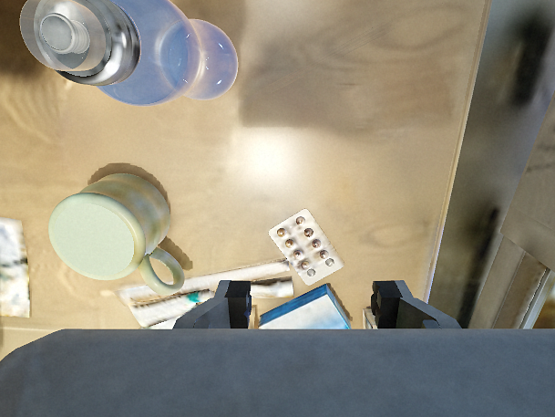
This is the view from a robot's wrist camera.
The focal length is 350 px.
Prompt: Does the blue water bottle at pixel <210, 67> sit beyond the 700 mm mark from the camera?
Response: Nope

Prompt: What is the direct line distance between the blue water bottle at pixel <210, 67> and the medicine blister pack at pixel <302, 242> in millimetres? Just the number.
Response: 232

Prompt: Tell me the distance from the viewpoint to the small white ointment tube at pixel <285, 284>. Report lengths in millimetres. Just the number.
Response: 450

